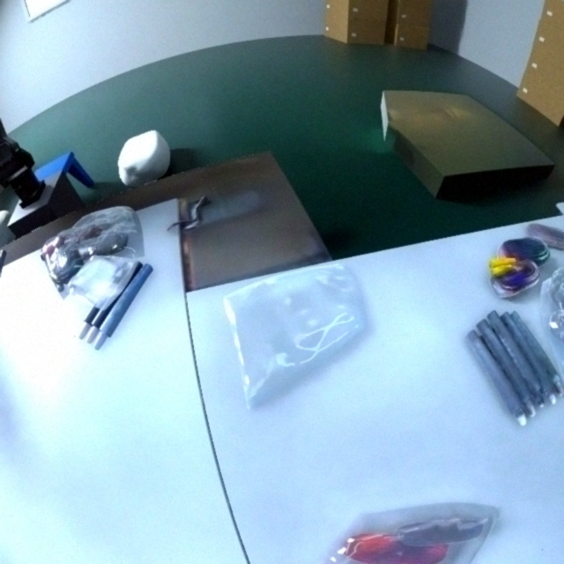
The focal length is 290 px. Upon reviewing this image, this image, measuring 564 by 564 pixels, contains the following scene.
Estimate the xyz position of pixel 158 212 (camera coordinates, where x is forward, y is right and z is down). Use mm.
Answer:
(389, -184, -103)

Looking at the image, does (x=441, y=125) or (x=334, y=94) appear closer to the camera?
(x=441, y=125)

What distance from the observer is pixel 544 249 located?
0.29 m

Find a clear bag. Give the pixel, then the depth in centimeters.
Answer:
(278, 339), 26.8 centimeters

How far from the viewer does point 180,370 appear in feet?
0.86

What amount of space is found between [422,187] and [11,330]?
118.0 cm

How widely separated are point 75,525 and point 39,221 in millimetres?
599

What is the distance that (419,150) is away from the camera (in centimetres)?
87.0

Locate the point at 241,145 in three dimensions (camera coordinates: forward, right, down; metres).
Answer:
(1.085, -0.166, -0.565)

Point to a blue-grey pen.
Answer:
(521, 391)

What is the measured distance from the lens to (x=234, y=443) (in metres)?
0.23

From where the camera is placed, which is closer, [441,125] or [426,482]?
[426,482]

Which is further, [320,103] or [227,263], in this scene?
[320,103]

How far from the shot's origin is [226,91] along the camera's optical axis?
1496 millimetres

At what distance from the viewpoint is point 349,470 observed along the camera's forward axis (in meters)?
0.21

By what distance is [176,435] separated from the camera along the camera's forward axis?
22.8cm

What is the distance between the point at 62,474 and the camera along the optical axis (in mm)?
194

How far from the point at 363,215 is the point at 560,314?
65.4cm

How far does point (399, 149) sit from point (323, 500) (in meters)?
1.15
